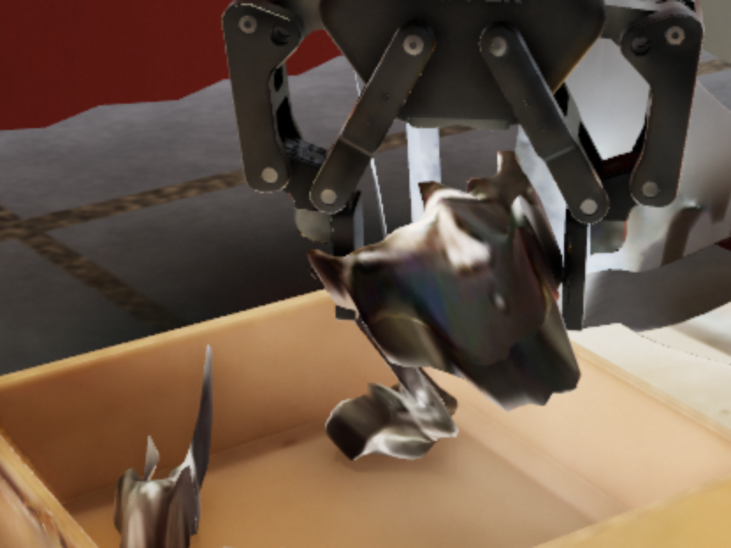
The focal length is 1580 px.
> So is the crumpled dark fragment at 503,292 further from the camera than 50 inches, would you say? Answer yes or no.
No.
> Which one is closer up, pixel 549,230 or pixel 390,517?
Between pixel 549,230 and pixel 390,517, the one closer to the camera is pixel 549,230.
> What's the length of the vector from the crumpled dark fragment at 503,292 to pixel 368,23 in inches?
The Euclidean distance from the crumpled dark fragment at 503,292 to pixel 368,23 measures 3.5 inches.
> Could you check which is nearer to the camera, pixel 475,204 or pixel 535,454?
When pixel 475,204 and pixel 535,454 are compared by distance to the camera, the closer is pixel 475,204.
